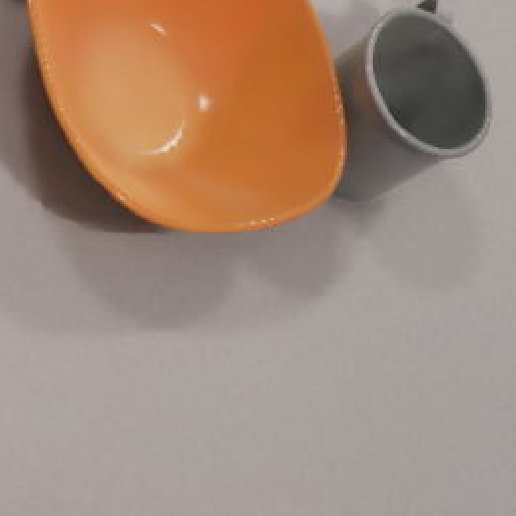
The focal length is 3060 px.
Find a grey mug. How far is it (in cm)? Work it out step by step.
Pixel: (430, 93)
Opposite edges: (361, 37), (427, 170)
Size in the image = sqrt((427 - 361)^2 + (170 - 37)^2) = 148 px
True size ≈ 8.2 cm
Distance from the camera = focal length * true size / size in the image = 3060 * 8.2 / 148 = 169.5 cm
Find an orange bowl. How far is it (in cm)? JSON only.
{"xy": [150, 110], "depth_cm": 165.9}
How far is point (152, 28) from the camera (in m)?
1.68
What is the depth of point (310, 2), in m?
1.76
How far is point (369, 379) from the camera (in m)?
1.68
